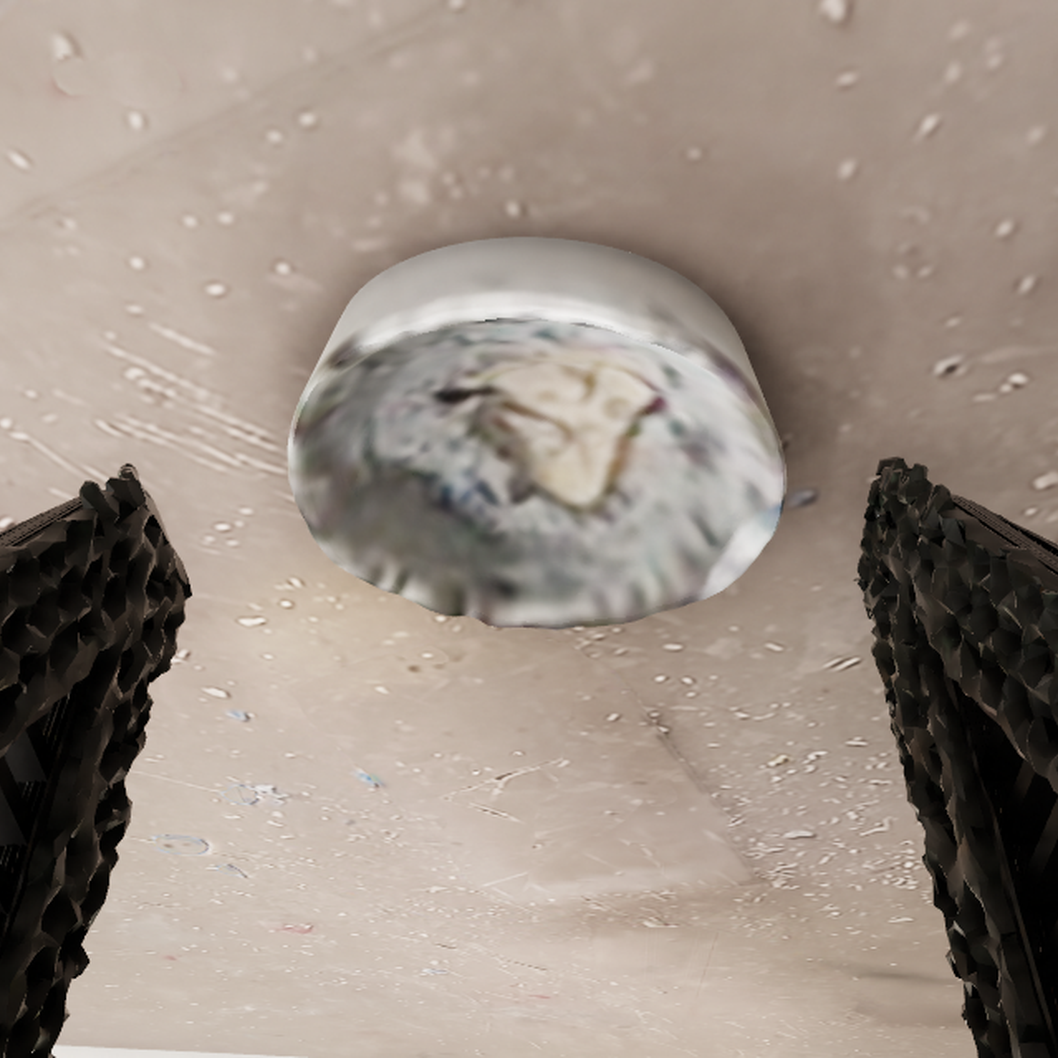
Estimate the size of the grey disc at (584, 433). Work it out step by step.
Real span: about 4.7 cm
Opposite edges: (289, 433), (778, 433)
Span in the image = 778 - 289 = 489 px
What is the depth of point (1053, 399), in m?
0.111
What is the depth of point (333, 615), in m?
0.145
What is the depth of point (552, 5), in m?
0.081
